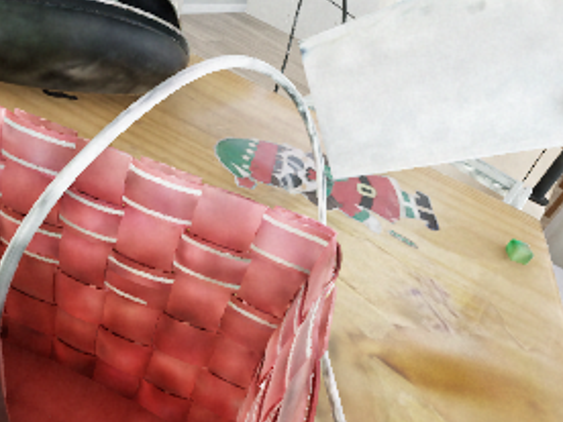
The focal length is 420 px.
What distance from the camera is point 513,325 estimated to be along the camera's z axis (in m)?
0.235

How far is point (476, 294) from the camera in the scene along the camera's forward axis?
0.811ft

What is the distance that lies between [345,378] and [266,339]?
2.90 inches

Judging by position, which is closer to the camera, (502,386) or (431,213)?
(502,386)

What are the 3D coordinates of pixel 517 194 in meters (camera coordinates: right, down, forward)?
(0.524, -0.038, 0.896)

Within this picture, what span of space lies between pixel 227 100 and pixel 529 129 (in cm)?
23.1

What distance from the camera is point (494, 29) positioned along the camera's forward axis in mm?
185

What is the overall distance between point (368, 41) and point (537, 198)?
0.949 m

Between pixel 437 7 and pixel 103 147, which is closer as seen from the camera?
pixel 103 147

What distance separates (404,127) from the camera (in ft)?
0.671

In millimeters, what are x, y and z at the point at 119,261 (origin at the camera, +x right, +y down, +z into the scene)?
(-44, 14, 121)

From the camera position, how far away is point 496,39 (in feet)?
0.606

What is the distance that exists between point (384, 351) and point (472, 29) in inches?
6.10

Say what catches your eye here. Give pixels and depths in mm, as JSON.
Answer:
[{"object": "bucket", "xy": [510, 76], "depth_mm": 187}, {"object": "black case", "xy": [15, 15], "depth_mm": 240}]

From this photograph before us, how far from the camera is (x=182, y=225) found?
11.3 centimetres

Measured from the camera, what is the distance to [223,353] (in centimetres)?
12.7

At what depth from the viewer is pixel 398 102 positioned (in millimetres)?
199

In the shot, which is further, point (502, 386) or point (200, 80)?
point (200, 80)
